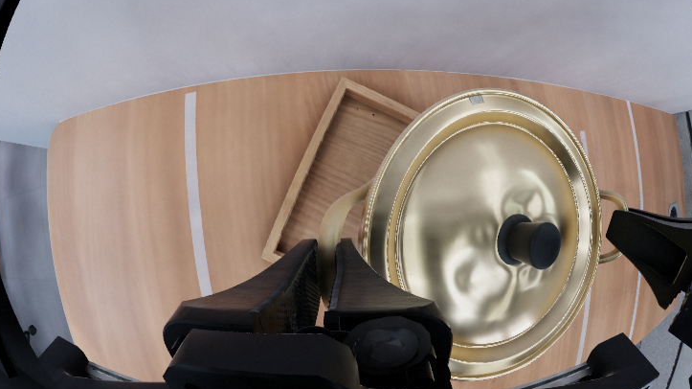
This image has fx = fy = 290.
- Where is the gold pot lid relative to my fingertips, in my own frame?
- right 6 centimetres, up 1 centimetre, forward 2 centimetres
